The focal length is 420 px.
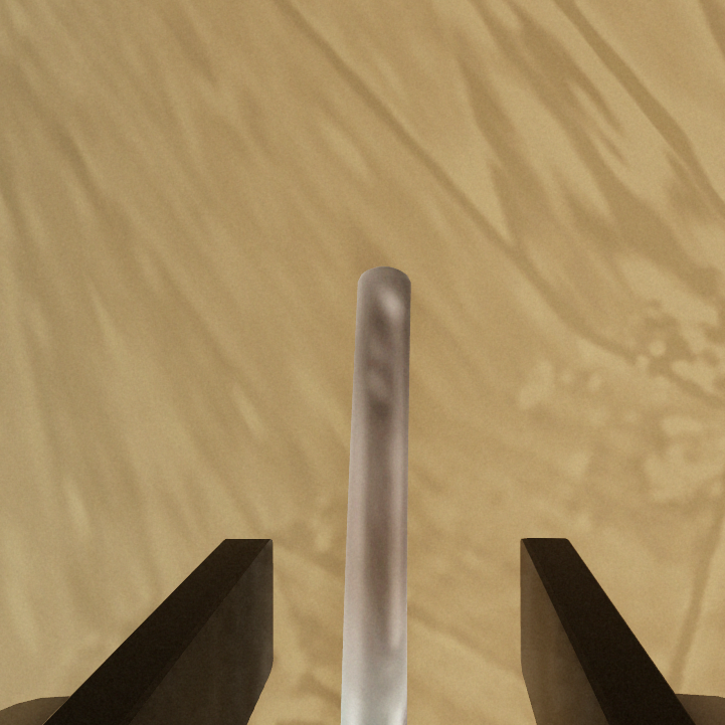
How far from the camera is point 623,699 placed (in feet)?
0.123

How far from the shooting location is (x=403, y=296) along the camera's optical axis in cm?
9.0

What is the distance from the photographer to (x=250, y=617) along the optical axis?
0.069 m

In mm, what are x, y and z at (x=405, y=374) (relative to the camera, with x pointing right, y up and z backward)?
(12, -2, -88)

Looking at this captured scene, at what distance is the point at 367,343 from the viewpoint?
88 millimetres

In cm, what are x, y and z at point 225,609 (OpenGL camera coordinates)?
(-1.5, -3.2, -6.1)

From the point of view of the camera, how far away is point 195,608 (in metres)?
0.059

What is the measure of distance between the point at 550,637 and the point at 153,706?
0.145ft

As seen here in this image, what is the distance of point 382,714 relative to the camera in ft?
0.253

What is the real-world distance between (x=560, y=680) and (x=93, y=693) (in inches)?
1.93

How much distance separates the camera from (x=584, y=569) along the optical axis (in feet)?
0.190

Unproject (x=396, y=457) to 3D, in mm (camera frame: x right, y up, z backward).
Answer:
(10, -18, -84)

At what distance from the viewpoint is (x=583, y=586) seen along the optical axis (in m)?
0.054

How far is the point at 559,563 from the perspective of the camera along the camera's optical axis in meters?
0.060

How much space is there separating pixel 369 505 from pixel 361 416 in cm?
1.7
